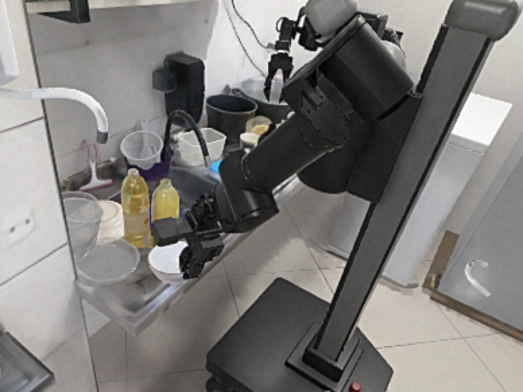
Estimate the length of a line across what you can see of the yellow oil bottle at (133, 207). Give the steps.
Actual size ~ 7.1 cm
Endpoints: (122, 208), (149, 207)
Size in the image = sqrt((149 - 122)**2 + (208 - 207)**2) = 27 px
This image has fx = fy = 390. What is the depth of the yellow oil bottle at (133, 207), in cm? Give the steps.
Distance = focal length * actual size / size in the image = 390 * 7.1 / 27 = 102.6 cm
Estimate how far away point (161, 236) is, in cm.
73.8
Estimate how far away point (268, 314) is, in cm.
167.5
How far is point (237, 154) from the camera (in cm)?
67.4
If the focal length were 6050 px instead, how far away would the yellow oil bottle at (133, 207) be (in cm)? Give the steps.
Distance = focal length * actual size / size in the image = 6050 * 7.1 / 27 = 1590.9 cm
